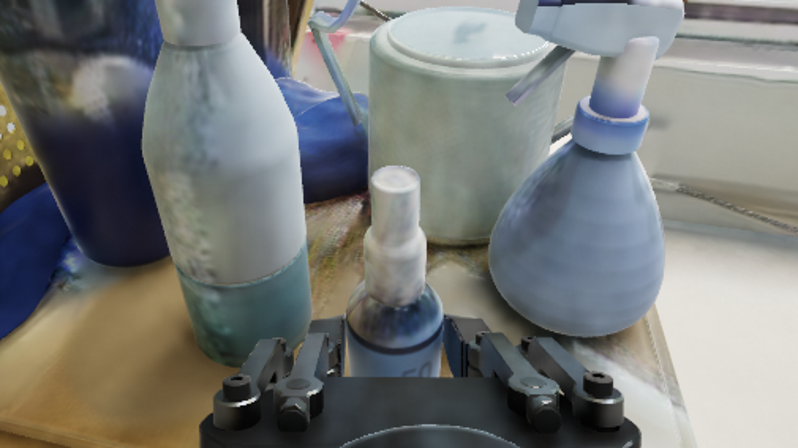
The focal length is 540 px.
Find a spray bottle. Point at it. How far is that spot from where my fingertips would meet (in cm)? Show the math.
Where the fingertips would meet: pixel (393, 319), depth ≈ 23.1 cm
Spray bottle: pixel (582, 253), depth ≈ 26.1 cm
Ahead = object depth − fingertip depth = 26.1 − 23.1 = 3.0 cm
Right of the fingertips ≈ 9.3 cm
Down from the fingertips ≈ -2.4 cm
Total distance = √(ahead² + right² + down²) = √(3.0² + 9.3² + (-2.4)²) = 10.1 cm
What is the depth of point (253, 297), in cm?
25.2
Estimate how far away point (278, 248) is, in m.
0.245
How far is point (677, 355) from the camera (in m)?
0.737
